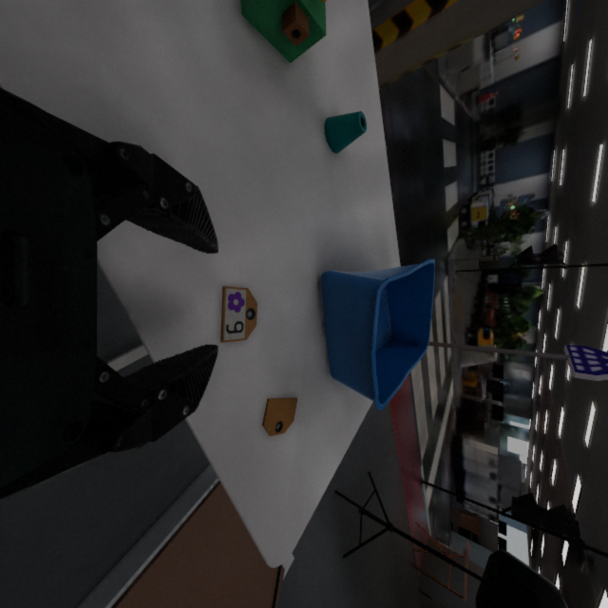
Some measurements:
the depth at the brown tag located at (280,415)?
30.1 cm
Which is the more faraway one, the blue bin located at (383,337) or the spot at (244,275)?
The blue bin located at (383,337)
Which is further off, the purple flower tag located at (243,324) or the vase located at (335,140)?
The vase
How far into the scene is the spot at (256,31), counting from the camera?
26.5 cm
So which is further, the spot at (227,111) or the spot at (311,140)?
The spot at (311,140)
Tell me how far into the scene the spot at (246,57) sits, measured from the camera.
25.5 cm
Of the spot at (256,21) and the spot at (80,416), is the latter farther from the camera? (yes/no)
No
